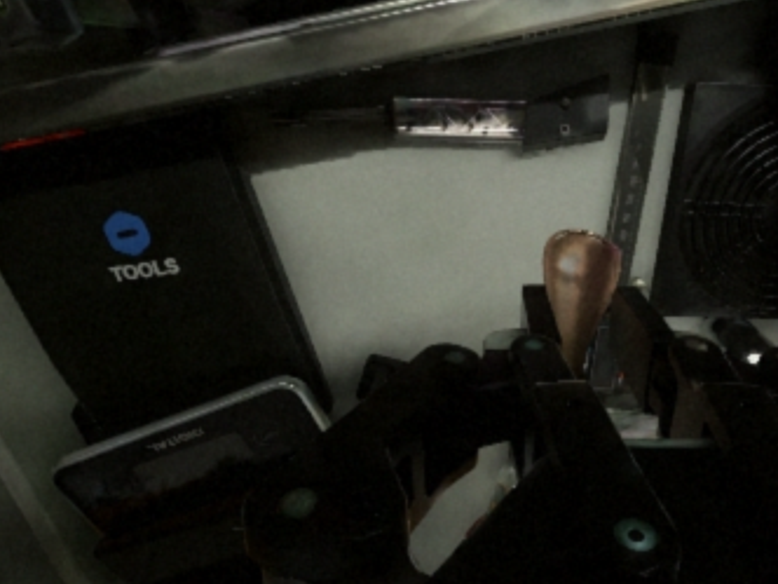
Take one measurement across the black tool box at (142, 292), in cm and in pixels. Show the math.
True size: about 13.4 cm
Edge pixels: (35, 333), (273, 242)
Size in the image = sqrt((273 - 35)^2 + (333 - 242)^2) = 255 px
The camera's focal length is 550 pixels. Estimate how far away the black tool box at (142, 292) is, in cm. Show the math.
Distance from the camera = focal length * true size / size in the image = 550 * 13.4 / 255 = 28.9 cm
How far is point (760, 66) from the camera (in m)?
0.273
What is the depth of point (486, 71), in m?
0.272
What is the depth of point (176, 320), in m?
0.284
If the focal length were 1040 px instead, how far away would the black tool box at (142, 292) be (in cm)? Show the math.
Distance from the camera = focal length * true size / size in the image = 1040 * 13.4 / 255 = 54.7 cm
